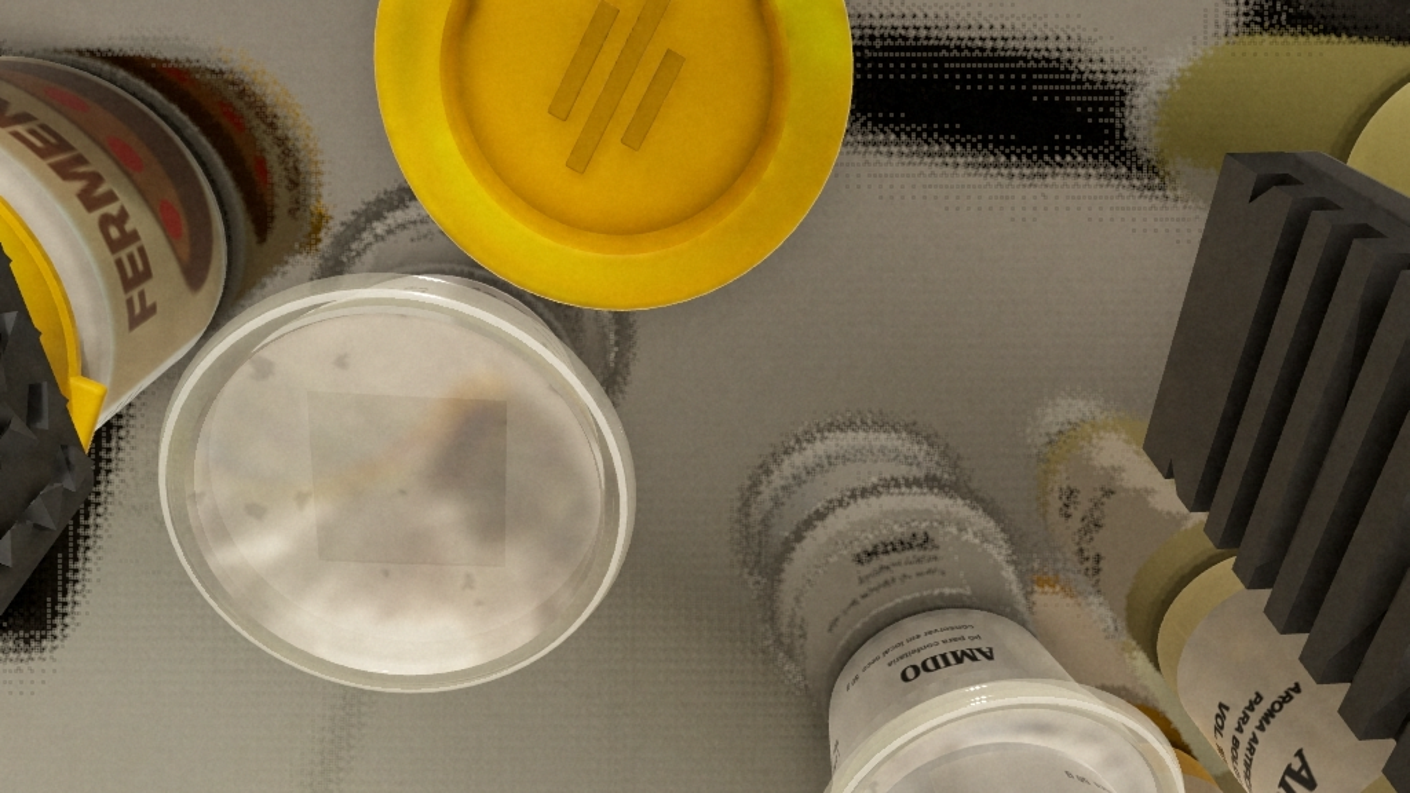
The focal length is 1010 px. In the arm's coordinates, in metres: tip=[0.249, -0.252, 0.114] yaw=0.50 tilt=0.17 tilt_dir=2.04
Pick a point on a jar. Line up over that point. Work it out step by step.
Jar: pixel (116, 262)
Where the gripper would land: (636, 186)
Offset right in the image: about -0.071 m
Offset up in the image: about -0.011 m
Image right, in the arm's axes = (cos(yaw), sin(yaw)) = (cos(0.50), sin(0.50)) = (0.878, 0.479)
Image up, in the arm's axes = (-sin(yaw), cos(yaw)) = (-0.479, 0.878)
Move = offset right * image right + offset up * image up = -0.071 * (0.878, 0.479) + (-0.011) * (-0.479, 0.878) = (-0.057, -0.044) m
Target = tip + move = (0.249, -0.252) + (-0.057, -0.044) = (0.192, -0.296) m
Length of the move = sqrt((-0.057)^2 + (-0.044)^2) = 0.072 m
Lined up before moving (within 0.02 m)? 0.072 >= 0.02, so no
